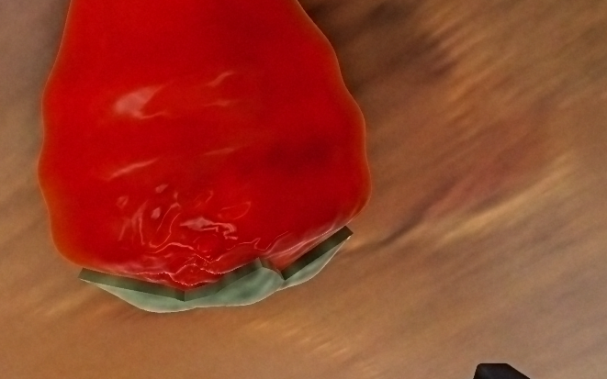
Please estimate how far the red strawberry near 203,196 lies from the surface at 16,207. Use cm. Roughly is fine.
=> 6 centimetres
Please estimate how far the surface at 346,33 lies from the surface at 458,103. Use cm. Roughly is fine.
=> 2 centimetres
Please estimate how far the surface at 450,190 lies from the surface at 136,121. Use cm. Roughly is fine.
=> 7 centimetres
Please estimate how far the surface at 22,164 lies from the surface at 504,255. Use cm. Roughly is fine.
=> 8 centimetres
